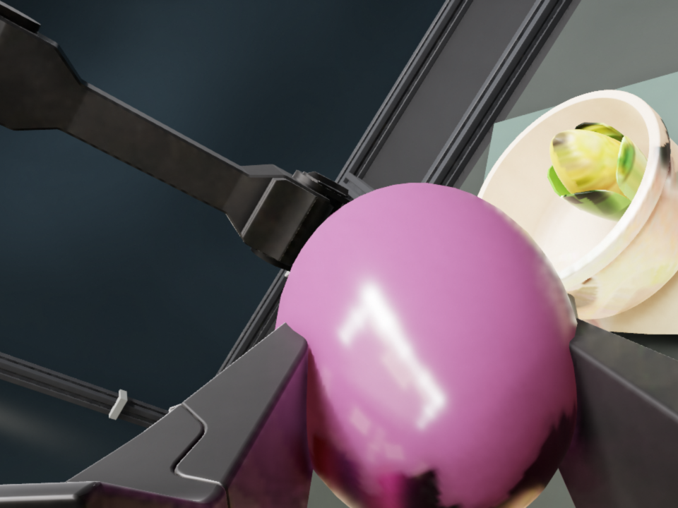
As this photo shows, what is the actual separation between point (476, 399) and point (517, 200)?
369 mm

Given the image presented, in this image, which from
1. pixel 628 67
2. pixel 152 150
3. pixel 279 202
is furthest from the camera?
pixel 279 202

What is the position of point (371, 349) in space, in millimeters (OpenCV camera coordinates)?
(4, 12, 86)

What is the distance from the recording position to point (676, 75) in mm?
410

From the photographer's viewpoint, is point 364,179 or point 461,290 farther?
point 364,179

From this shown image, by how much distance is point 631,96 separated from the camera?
1.159 ft

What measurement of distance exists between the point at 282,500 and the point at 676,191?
0.312 metres

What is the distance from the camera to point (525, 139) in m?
0.415

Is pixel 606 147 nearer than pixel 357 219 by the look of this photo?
No

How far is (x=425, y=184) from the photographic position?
118 millimetres

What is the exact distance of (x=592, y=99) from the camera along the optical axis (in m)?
0.379

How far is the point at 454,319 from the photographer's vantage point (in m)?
0.084

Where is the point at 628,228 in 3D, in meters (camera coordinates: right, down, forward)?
(0.135, -0.012, 0.317)

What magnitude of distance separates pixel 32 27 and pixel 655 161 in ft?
1.375

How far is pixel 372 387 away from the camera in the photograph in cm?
8.4

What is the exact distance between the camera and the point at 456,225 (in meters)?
0.098

